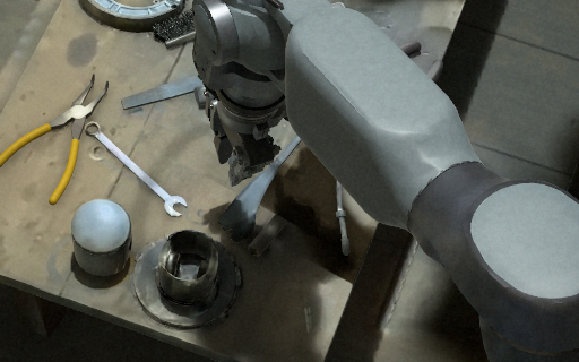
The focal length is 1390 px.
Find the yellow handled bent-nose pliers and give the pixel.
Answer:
(81,112)

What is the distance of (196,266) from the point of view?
1.405 meters

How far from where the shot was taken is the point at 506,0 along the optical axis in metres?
1.927

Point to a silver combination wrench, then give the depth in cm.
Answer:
(123, 160), 146.5 cm

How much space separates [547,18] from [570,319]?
3.707 ft

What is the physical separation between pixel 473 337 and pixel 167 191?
1.454 feet

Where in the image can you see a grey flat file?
(135, 102)

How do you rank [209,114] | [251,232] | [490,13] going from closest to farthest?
1. [209,114]
2. [251,232]
3. [490,13]

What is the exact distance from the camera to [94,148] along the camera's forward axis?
1.474 metres

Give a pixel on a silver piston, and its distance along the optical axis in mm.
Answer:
[109,247], 1355 mm

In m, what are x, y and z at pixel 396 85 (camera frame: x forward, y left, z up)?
(0.988, -0.076, 0.068)

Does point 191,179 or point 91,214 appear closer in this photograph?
point 91,214

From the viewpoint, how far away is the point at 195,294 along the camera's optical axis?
1367 millimetres

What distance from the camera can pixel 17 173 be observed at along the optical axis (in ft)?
4.761

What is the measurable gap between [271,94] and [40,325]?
54.5cm

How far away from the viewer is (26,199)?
1.437m

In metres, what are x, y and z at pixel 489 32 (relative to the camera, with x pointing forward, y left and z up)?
(1.897, -0.273, 0.203)

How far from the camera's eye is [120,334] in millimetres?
1620

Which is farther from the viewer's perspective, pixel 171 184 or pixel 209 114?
pixel 171 184

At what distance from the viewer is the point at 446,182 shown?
94.1 cm

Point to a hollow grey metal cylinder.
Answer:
[179, 281]

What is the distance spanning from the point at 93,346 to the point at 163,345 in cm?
8.1
